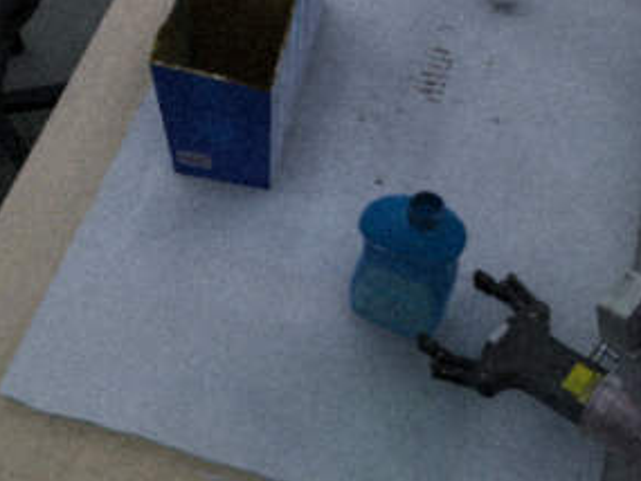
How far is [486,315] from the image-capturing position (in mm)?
884

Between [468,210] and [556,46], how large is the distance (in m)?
0.236

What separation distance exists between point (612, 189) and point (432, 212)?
0.302 metres

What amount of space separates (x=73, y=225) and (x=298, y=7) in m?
0.288

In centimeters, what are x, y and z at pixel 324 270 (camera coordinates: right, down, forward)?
(0.5, 2.7, 90.2)

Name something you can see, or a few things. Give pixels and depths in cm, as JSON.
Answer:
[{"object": "blue bottle", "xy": [405, 300], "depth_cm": 80.8}]

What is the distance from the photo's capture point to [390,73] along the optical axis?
39.81 inches

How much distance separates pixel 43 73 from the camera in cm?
181.2

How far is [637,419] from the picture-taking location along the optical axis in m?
0.702

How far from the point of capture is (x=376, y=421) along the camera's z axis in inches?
32.92

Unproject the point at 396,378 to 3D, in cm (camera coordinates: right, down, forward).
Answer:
(6.8, 12.0, 85.4)

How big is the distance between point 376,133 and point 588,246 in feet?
0.774

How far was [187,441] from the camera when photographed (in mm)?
826

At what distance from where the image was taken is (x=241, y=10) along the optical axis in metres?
0.867

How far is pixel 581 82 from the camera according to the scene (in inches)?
39.91
